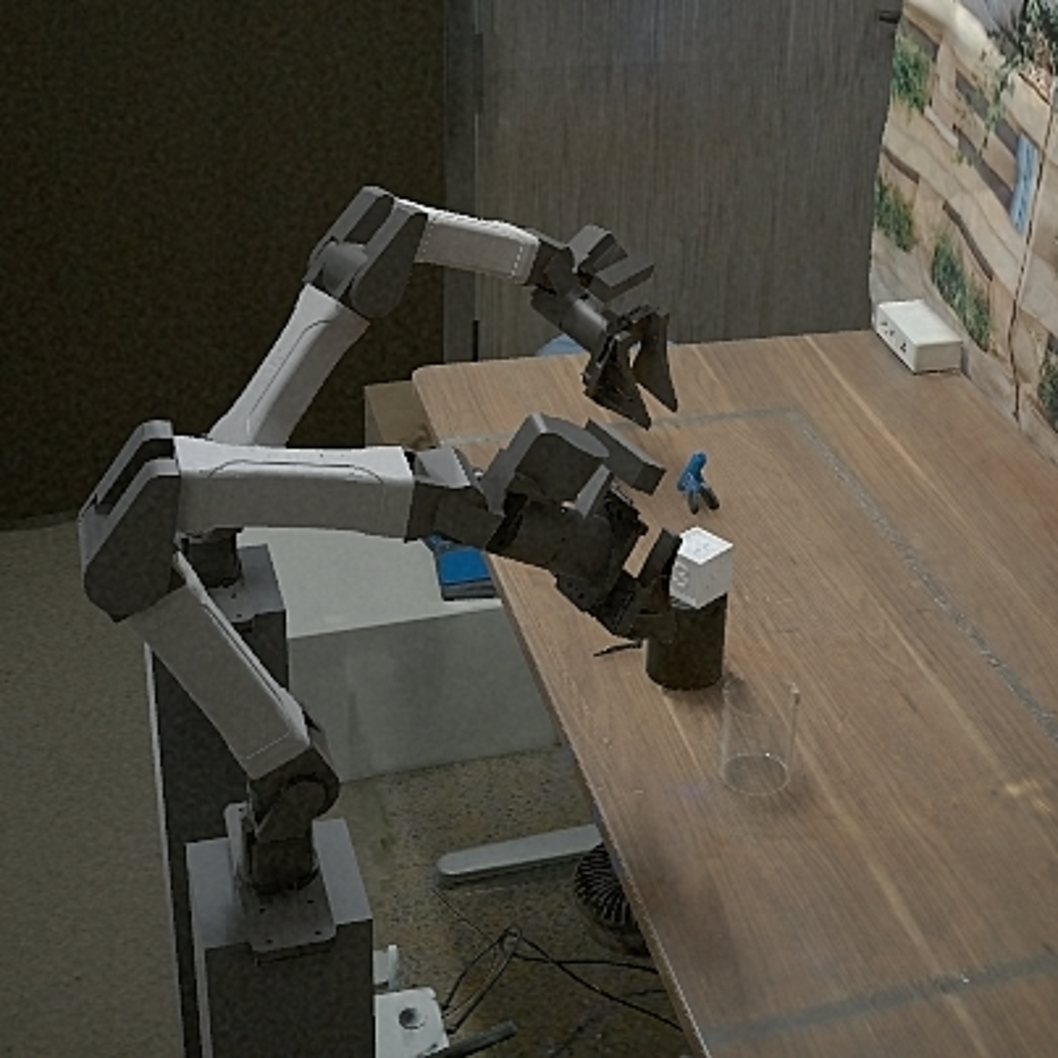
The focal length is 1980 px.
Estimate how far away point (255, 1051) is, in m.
1.719
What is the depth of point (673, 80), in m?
3.956
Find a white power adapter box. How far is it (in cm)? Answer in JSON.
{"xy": [914, 337], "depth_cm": 272.6}
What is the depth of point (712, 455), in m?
2.481
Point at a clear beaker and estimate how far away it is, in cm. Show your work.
Position in the image: (762, 744)
Edges: (756, 795), (762, 672)
Apparent size = sqrt((762 - 756)**2 + (795 - 672)**2) = 123 px
Actual size ~ 11.6 cm
Depth = focal length * actual size / apparent size = 1980 * 11.6 / 123 = 186.7 cm
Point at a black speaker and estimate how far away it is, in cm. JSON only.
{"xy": [699, 631], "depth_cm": 198.8}
